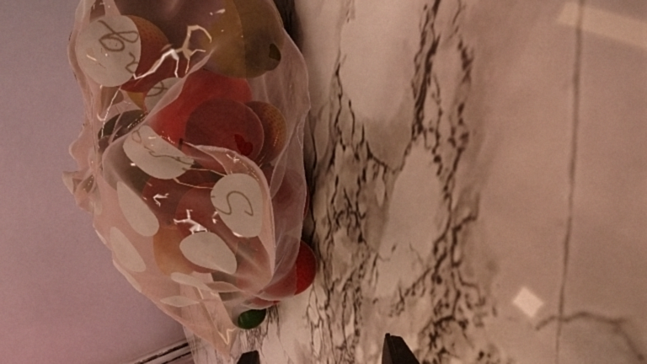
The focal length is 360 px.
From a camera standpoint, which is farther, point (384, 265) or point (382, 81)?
point (384, 265)

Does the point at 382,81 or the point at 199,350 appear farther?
the point at 199,350

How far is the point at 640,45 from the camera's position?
2.95 inches

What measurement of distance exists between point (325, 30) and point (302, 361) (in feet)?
0.71

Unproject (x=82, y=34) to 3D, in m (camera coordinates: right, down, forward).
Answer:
(-0.103, -0.063, 0.155)

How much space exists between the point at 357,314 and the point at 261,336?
17.2 cm

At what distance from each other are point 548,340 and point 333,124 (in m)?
0.12

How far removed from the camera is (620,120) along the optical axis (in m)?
0.08

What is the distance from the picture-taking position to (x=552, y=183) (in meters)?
0.09

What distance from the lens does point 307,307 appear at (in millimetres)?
233

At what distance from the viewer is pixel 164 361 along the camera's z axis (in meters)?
0.78

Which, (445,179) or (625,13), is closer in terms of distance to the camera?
(625,13)

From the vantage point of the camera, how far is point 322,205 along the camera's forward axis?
19.3 centimetres

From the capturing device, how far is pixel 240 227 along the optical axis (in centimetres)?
15.3

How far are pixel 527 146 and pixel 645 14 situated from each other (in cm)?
3.6

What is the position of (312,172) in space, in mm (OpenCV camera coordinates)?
(-6, -5, 195)

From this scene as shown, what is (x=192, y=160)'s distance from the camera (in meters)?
0.15
